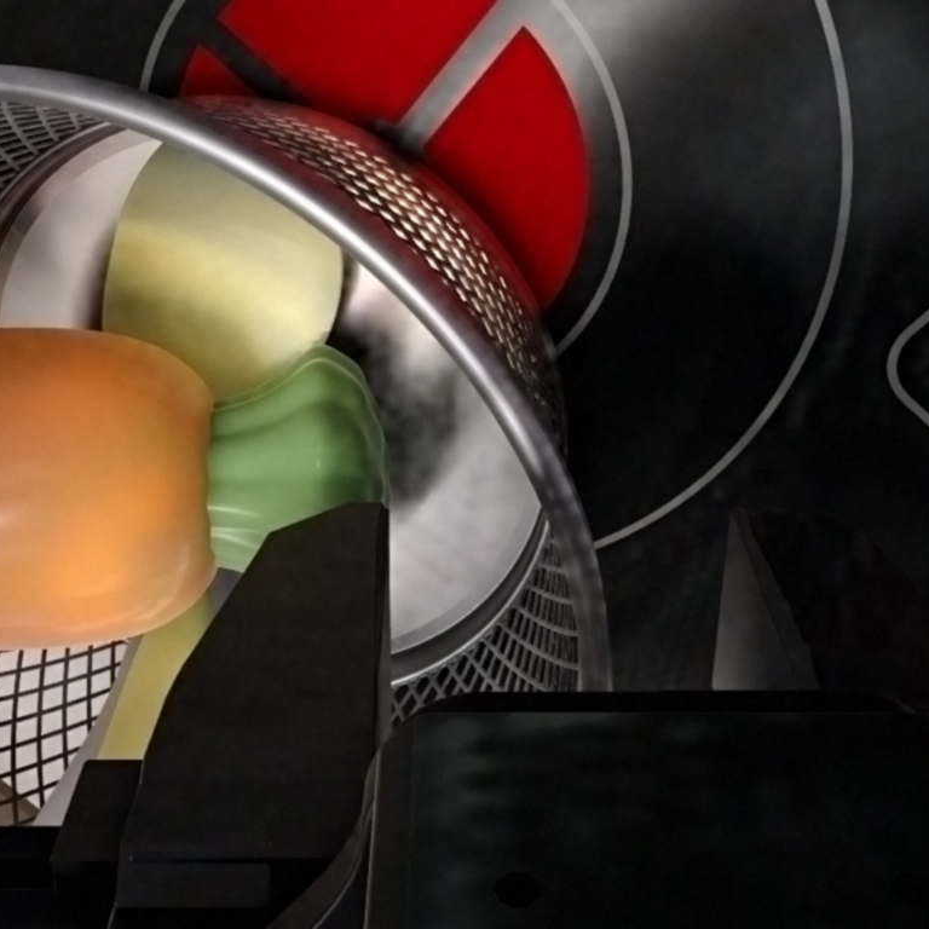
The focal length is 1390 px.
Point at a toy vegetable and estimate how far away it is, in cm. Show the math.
Pixel: (39, 432)
Endpoints: (169, 353), (169, 620)
Size in pixels = 620 - 353 = 267 px
Actual size: about 3.0 cm
Depth = focal length * actual size / size in pixels = 1390 * 3.0 / 267 = 15.6 cm
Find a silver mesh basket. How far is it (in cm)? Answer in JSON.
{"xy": [505, 474], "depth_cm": 17.5}
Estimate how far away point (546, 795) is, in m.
0.060
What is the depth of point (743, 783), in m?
0.061
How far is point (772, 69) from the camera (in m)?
0.148
